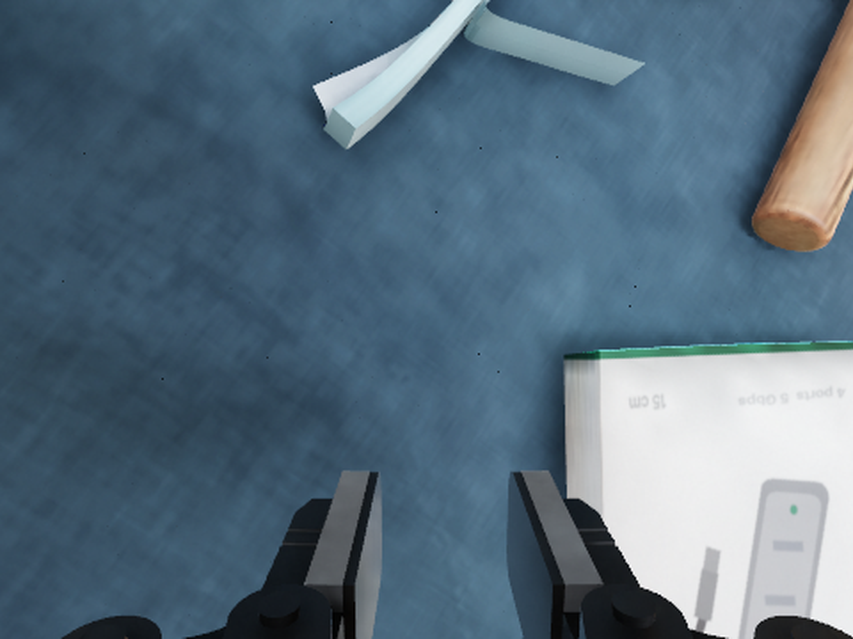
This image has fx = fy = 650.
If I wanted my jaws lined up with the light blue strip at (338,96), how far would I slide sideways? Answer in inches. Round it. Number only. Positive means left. +1
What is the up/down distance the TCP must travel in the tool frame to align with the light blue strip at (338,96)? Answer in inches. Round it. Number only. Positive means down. -3
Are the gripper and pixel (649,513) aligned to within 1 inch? no
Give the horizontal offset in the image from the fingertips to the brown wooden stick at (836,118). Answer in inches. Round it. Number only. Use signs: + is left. -5
